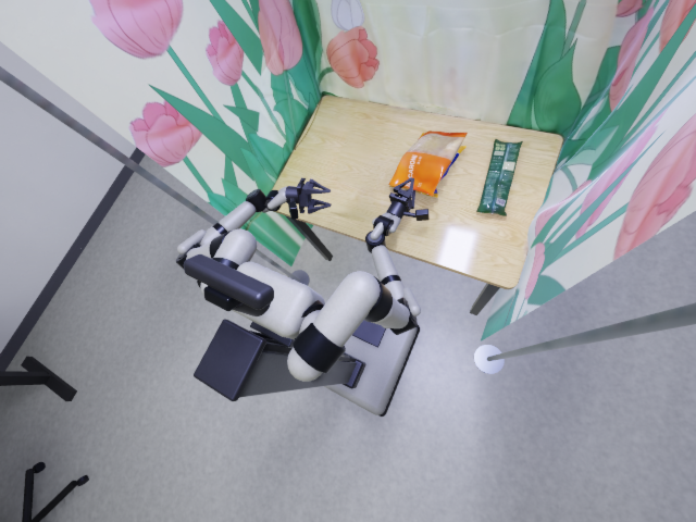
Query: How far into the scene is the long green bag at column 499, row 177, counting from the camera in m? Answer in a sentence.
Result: In camera coordinates, the long green bag at column 499, row 177 has a depth of 1.11 metres.
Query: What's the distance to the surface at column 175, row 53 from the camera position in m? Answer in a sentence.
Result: The range from the camera to the surface at column 175, row 53 is 0.81 metres.
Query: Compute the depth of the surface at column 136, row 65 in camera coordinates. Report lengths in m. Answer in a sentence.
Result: Along the camera's viewing axis, the surface at column 136, row 65 is 0.75 metres out.
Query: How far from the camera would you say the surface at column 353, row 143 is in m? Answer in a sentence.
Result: Relative to the camera, the surface at column 353, row 143 sits at a depth of 1.33 metres.
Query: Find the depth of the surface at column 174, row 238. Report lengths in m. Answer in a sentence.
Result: Measured from the camera, the surface at column 174, row 238 is 2.36 metres away.
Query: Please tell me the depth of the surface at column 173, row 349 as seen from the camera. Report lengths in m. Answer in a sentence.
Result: The depth of the surface at column 173, row 349 is 2.06 metres.
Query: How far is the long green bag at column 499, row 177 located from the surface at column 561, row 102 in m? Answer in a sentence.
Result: The vector from the long green bag at column 499, row 177 to the surface at column 561, row 102 has a length of 0.29 metres.
